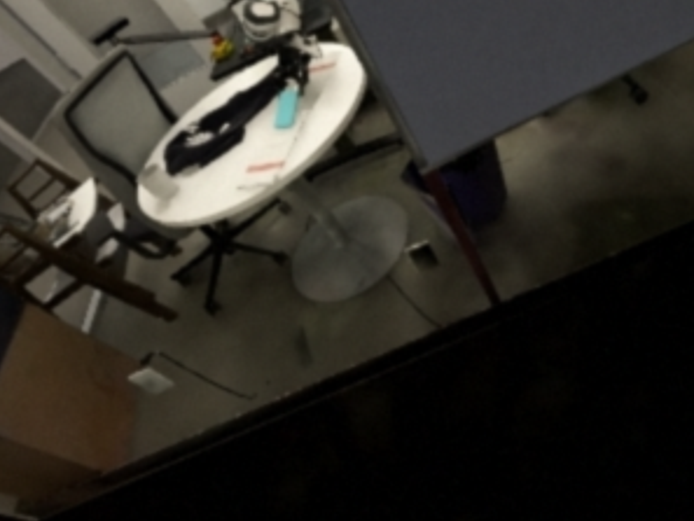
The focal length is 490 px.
The image puts the office chair at column 122, row 96 at a depth of 1.94 metres.
Comparing how far point column 283, row 26 and point column 204, row 498 are from the camera, the nearer is point column 283, row 26.
Depth comparison of point column 293, row 414 and point column 512, row 304: the farther is point column 293, row 414.
Straight-line distance, the office chair at column 122, row 96 to point column 283, row 26: 0.70 metres.
From the lens, point column 1, row 428 is about 1.84 metres away.
The straight-line distance between point column 1, row 428 and point column 604, row 459 is 1.88 metres.
